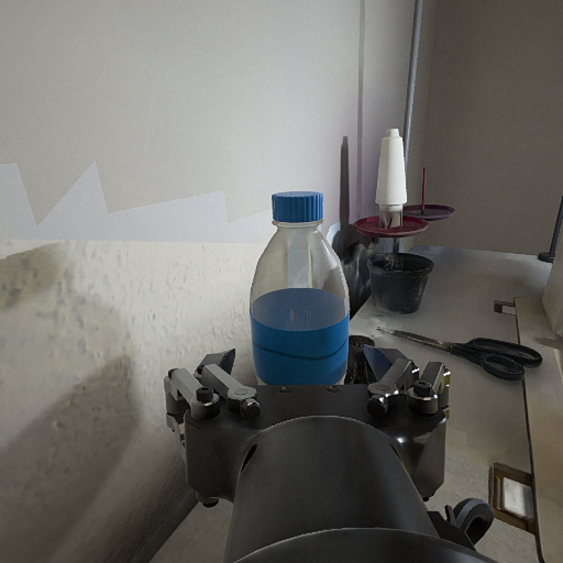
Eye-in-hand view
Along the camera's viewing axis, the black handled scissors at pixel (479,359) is 40.0 centimetres out.
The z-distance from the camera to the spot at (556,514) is 24.1 centimetres.
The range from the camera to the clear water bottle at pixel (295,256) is 18.7 centimetres.
